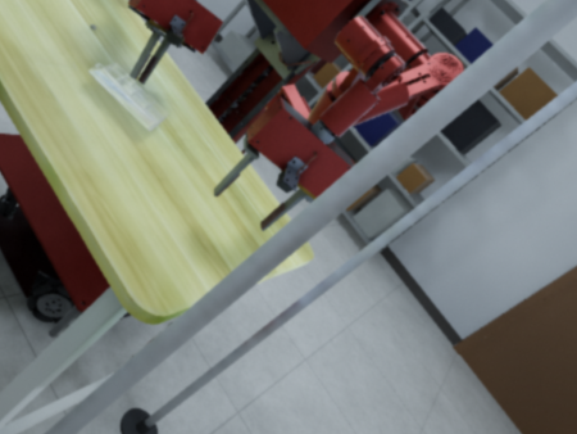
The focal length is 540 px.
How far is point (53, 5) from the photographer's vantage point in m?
1.015

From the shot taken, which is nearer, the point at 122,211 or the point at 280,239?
the point at 280,239

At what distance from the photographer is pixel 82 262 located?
1347mm

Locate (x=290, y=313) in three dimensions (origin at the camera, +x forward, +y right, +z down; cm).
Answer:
(127.3, 0.3, 22.3)

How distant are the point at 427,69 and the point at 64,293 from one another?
1.047m

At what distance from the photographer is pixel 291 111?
2.557ft

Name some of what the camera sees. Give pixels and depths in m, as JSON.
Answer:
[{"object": "clear plastic compartment box", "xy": [116, 78], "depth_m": 0.975}]

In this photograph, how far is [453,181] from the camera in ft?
3.644

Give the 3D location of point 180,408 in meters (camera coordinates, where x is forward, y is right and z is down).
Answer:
(1.657, -0.329, 0.577)

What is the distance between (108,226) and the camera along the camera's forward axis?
28.05 inches

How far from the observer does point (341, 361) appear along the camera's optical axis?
2640 millimetres

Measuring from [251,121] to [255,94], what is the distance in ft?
0.264

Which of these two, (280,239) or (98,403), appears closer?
(280,239)

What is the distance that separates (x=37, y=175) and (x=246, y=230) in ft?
2.424

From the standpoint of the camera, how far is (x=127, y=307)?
0.665 meters

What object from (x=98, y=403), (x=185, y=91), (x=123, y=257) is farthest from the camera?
(x=185, y=91)

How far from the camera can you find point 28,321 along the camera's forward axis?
143.1 cm

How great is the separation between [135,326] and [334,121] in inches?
47.42
